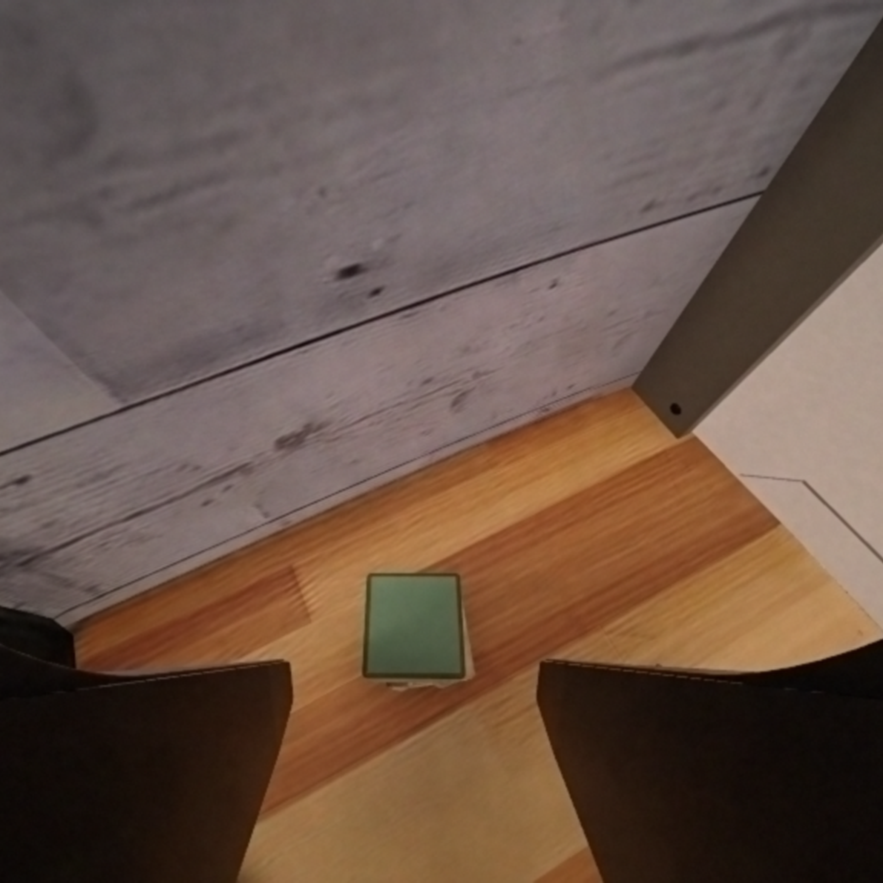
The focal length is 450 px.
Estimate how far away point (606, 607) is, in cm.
21.4
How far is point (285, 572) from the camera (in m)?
0.225
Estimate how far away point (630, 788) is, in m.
0.065
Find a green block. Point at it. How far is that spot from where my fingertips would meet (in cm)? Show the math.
Where the fingertips would meet: pixel (415, 678), depth ≈ 10.6 cm
Green block: pixel (403, 649), depth ≈ 13.0 cm
Forward = object depth − fingertip depth = 13.0 − 10.6 = 2.4 cm
Right of the fingertips ≈ -0.3 cm
Down from the fingertips ≈ 0.4 cm
Distance = √(forward² + right² + down²) = √(2.4² + (-0.3)² + 0.4²) = 2.5 cm
